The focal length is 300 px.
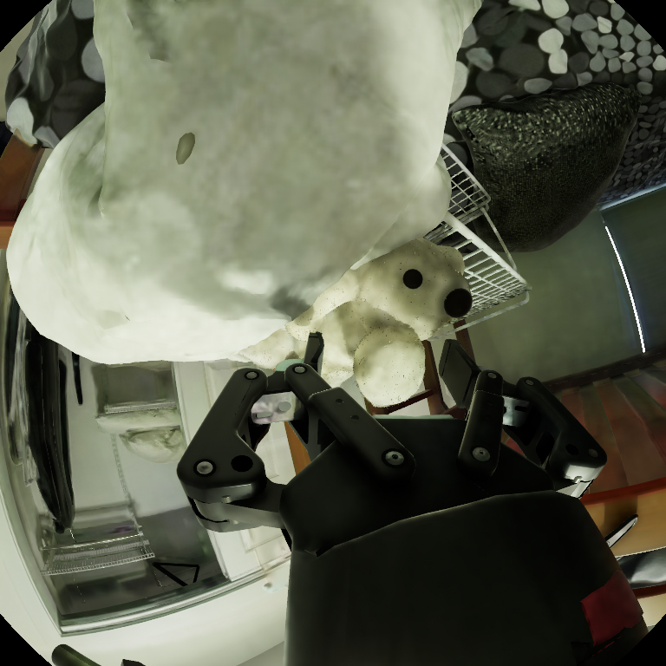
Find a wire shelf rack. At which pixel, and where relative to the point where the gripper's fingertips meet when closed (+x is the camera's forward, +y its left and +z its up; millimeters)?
(459, 161), offset (194, -157, 259)

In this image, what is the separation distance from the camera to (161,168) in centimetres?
6.5

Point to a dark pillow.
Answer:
(551, 138)

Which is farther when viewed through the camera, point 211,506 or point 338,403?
point 338,403

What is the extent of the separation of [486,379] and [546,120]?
21.83 inches

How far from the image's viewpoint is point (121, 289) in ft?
0.346

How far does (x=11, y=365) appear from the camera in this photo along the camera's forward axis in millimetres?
791

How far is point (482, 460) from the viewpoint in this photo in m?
0.070

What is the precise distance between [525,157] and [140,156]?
24.25 inches

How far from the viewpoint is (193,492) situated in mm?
65

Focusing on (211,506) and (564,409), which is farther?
(564,409)

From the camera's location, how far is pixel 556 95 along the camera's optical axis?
31.7 cm

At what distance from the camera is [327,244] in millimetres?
115

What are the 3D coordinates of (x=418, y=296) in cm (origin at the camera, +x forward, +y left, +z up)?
(14.0, -4.1, 1.8)

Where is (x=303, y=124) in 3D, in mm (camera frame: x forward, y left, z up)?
(76, 9, 64)

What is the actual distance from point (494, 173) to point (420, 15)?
0.538 m

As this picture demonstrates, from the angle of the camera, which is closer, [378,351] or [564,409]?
[564,409]

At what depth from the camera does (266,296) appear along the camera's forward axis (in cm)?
13.4

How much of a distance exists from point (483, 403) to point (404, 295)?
0.067m
